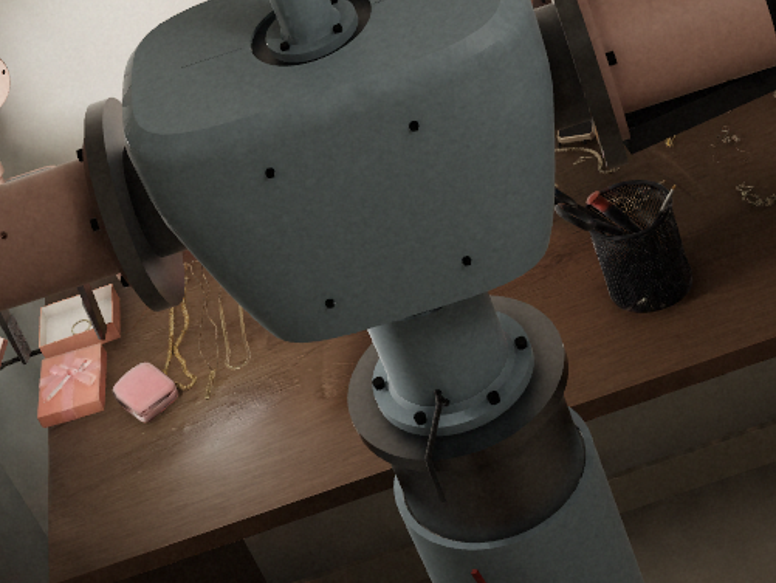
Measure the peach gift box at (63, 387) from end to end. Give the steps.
Physical size ≈ 7.3 cm
Edge pixels: (39, 395), (104, 376)
Size in pixels = √((104 − 39)² + (395 − 376)²) = 68 px
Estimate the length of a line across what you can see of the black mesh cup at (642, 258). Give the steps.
Physical size ≈ 12.7 cm
Edge pixels: (621, 181), (657, 311)
Size in pixels = √((657 − 621)² + (311 − 181)²) = 135 px
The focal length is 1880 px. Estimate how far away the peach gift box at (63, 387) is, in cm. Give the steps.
Distance from the camera = focal length × physical size ÷ size in pixels = 1880 × 7.3 ÷ 68 = 201.8 cm
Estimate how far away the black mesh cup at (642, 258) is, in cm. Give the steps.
Distance from the camera = focal length × physical size ÷ size in pixels = 1880 × 12.7 ÷ 135 = 176.9 cm
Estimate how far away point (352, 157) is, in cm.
129.7
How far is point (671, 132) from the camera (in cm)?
136.8
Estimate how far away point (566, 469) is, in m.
1.55
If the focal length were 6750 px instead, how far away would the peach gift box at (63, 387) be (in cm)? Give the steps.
Distance from the camera = focal length × physical size ÷ size in pixels = 6750 × 7.3 ÷ 68 = 724.6 cm
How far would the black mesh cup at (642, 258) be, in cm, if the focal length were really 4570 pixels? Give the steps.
Distance from the camera = focal length × physical size ÷ size in pixels = 4570 × 12.7 ÷ 135 = 429.9 cm
